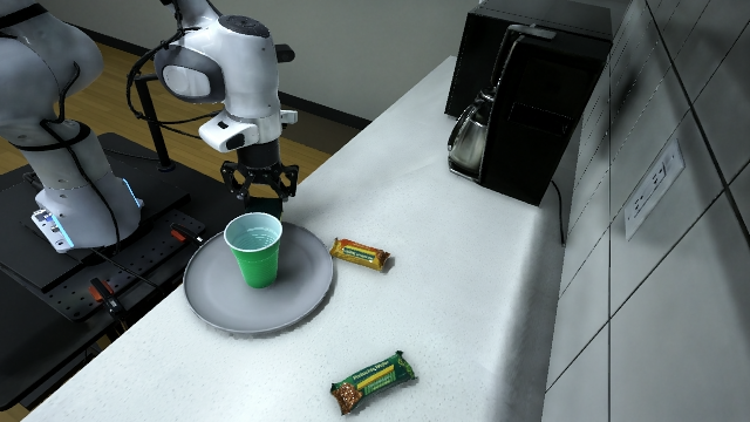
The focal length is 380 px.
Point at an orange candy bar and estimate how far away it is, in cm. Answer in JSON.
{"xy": [356, 256], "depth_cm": 73.9}
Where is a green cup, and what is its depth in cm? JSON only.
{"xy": [249, 246], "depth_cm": 68.4}
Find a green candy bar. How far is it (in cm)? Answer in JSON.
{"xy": [356, 388], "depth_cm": 54.2}
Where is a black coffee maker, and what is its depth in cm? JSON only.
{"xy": [551, 81], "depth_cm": 78.4}
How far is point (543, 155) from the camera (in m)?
0.875
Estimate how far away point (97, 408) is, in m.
0.512
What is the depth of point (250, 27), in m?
0.530
